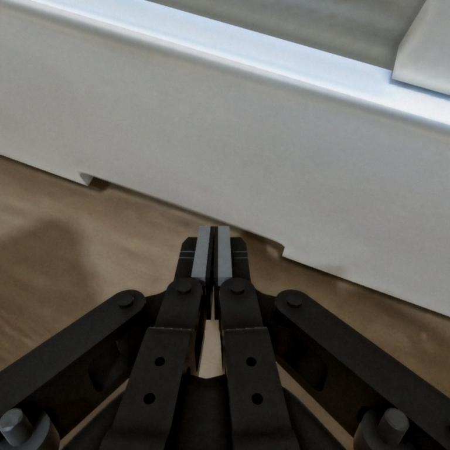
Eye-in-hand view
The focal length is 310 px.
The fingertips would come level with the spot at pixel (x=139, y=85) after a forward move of 3.5 cm.
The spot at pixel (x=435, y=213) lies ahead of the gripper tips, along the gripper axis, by 1.0 cm.
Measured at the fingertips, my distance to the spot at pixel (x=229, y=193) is 6.6 cm.
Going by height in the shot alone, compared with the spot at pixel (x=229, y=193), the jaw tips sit lower.
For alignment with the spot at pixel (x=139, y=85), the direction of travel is left.
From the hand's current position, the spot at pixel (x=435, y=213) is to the right.
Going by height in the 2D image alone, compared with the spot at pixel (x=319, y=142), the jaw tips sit lower.
